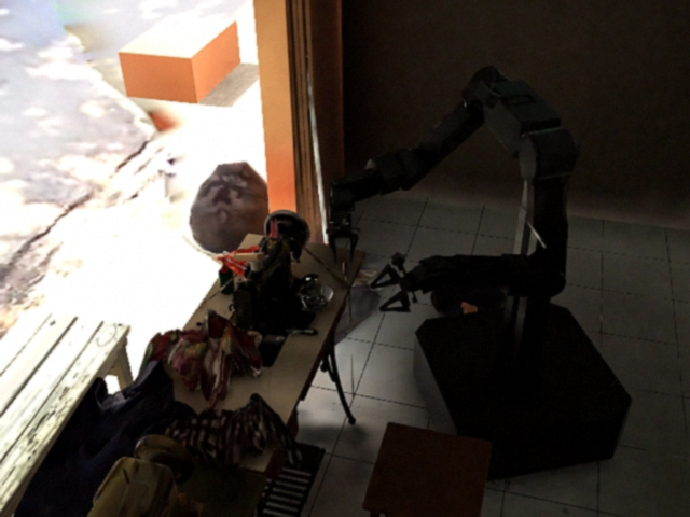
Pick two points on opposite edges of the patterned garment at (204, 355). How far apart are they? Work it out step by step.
True size ≈ 20.7 cm
Opposite edges: (189, 391), (222, 316)
Apparent size = √((222 − 189)² + (391 − 316)²) = 82 px
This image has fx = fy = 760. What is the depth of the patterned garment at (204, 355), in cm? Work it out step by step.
Distance from the camera = focal length × true size / apparent size = 760 × 20.7 / 82 = 191.9 cm
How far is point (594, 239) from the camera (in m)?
3.706
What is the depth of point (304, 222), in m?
2.173
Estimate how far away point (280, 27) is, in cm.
290.0
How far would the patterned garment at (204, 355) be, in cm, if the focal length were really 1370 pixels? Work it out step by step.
Distance from the camera = focal length × true size / apparent size = 1370 × 20.7 / 82 = 345.8 cm
